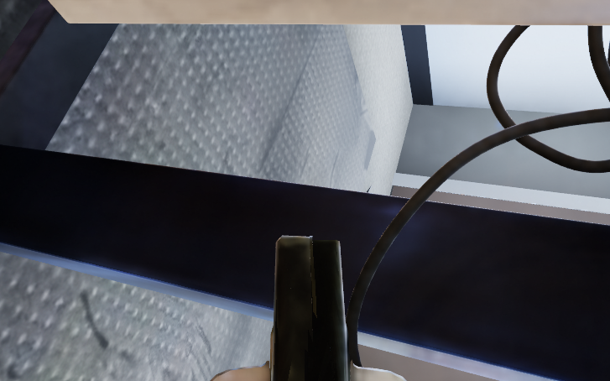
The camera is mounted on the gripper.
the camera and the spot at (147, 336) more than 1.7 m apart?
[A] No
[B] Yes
A
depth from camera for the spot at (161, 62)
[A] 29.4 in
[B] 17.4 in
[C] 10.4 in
A
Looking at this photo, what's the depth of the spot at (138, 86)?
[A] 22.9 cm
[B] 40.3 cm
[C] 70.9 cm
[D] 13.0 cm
C
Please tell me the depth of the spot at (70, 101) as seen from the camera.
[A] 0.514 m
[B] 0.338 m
A
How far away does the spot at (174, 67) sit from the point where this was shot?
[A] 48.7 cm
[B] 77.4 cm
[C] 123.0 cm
B
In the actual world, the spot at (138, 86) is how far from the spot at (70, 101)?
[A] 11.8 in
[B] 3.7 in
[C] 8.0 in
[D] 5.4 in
C
